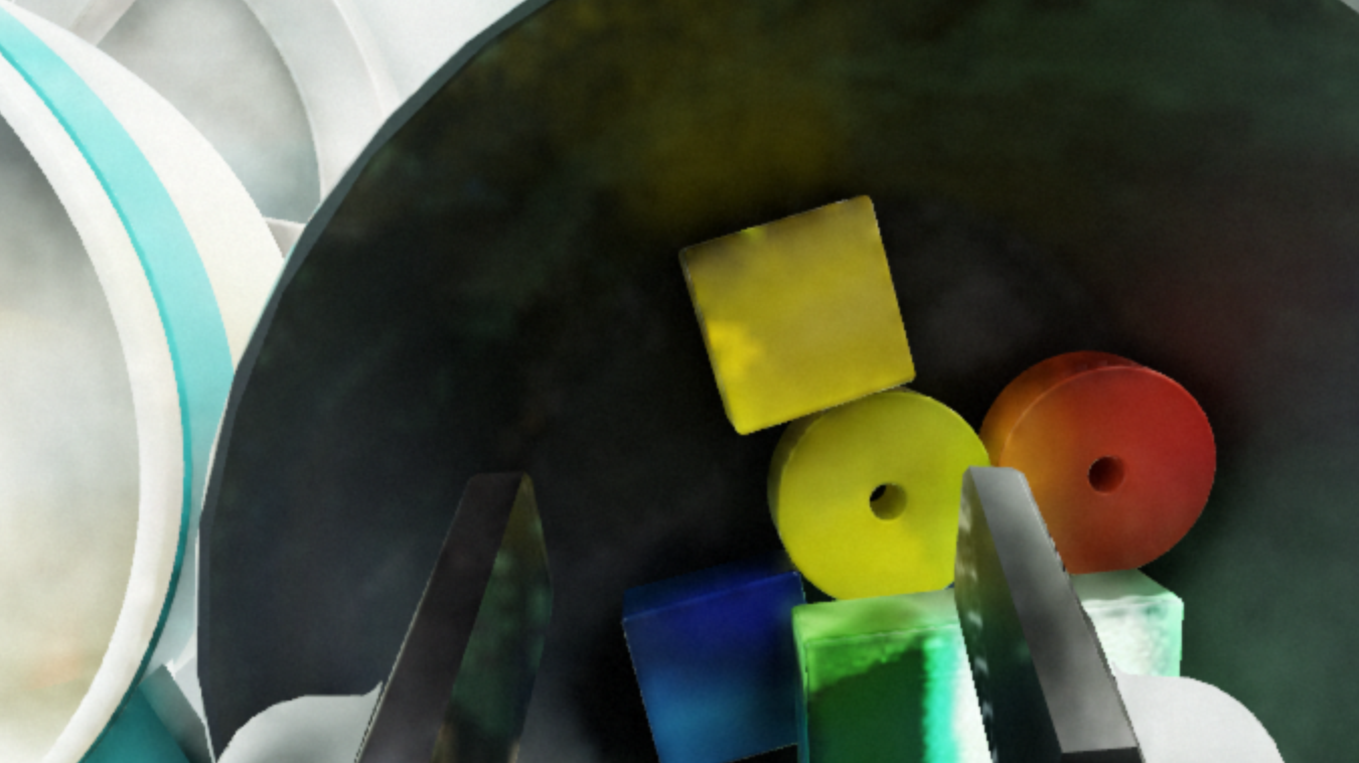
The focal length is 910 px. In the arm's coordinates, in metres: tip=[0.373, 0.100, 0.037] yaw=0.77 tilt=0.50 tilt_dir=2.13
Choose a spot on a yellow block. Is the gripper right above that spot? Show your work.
Yellow block: at (814, 347)
Going straight down, the gripper lands at: (721, 444)
Error right in the image ≈ 0.013 m
Error up in the image ≈ 0.018 m
Image right, in the arm's axes = (cos(yaw), sin(yaw)) = (cos(0.77), sin(0.77)) = (0.718, 0.696)
Image up, in the arm's axes = (-sin(yaw), cos(yaw)) = (-0.696, 0.718)
Move = error right · image right + error up · image up = 0.013 · (0.718, 0.696) + 0.018 · (-0.696, 0.718) = (-0.003, 0.022) m
Goal = tip + move = (0.373, 0.100) + (-0.003, 0.022) = (0.370, 0.122) m
Length of the move = √((-0.003)² + 0.022²) = 0.022 m
Lined up (within 0.02 m)? 0.022 ≥ 0.02, so no
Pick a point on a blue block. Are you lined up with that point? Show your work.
Blue block: at (739, 615)
Going straight down, the gripper lands at: (721, 444)
Error right in the image ≈ 0.003 m
Error up in the image ≈ -0.026 m
Image right, in the arm's axes = (cos(yaw), sin(yaw)) = (cos(0.77), sin(0.77)) = (0.718, 0.696)
Image up, in the arm's axes = (-sin(yaw), cos(yaw)) = (-0.696, 0.718)
Move = error right · image right + error up · image up = 0.003 · (0.718, 0.696) + (-0.026) · (-0.696, 0.718) = (0.020, -0.017) m
Goal = tip + move = (0.373, 0.100) + (0.020, -0.017) = (0.393, 0.083) m
Length of the move = √(0.020² + (-0.017)²) = 0.026 m
Lined up (within 0.02 m)? 0.026 ≥ 0.02, so no
